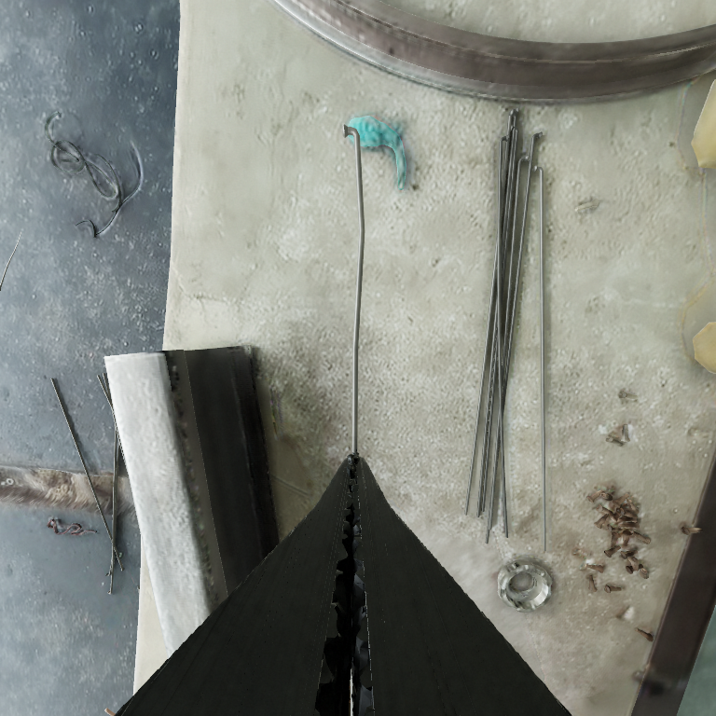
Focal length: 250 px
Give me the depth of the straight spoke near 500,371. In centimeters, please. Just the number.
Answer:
16.9
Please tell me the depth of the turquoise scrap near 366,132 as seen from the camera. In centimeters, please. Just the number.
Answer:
15.0
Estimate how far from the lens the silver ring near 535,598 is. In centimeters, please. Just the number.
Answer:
18.7
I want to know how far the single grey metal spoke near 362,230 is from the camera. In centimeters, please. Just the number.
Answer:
8.3
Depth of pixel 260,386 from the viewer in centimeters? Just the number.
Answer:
18.2
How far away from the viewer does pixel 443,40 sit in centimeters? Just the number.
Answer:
13.2
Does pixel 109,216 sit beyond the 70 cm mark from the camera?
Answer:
No.
